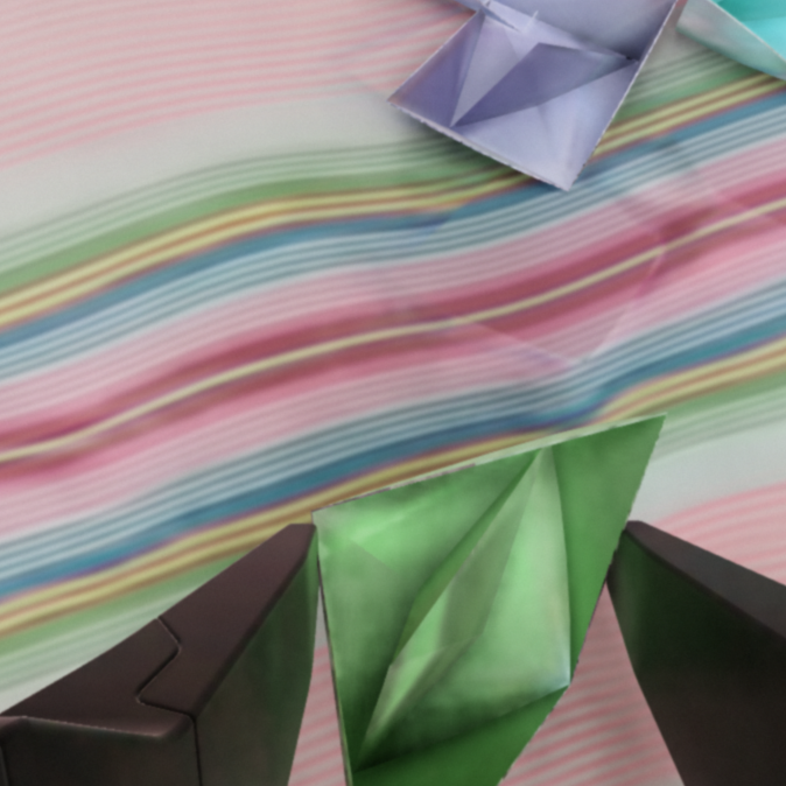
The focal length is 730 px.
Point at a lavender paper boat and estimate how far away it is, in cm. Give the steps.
Pixel: (546, 88)
Edges: (475, 13), (624, 95)
Apparent span = sqrt((624 - 475)^2 + (95 - 13)^2) = 170 px
Real span ≈ 4.1 cm
Distance = focal length * real span / apparent span = 730 * 4.1 / 170 = 17.6 cm
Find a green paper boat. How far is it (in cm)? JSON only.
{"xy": [495, 615], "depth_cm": 11.3}
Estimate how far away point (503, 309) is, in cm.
17.6
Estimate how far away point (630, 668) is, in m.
0.171
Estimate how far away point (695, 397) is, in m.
0.178
